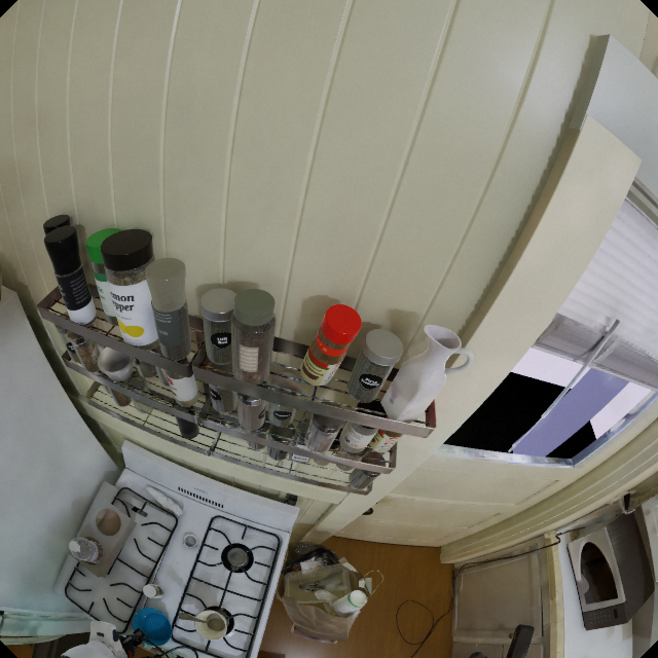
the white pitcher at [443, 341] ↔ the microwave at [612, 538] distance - 1387 millimeters
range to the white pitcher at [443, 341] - 314 millimeters
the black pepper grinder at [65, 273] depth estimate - 298 millimeters
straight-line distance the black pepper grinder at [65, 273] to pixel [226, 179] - 250 millimeters
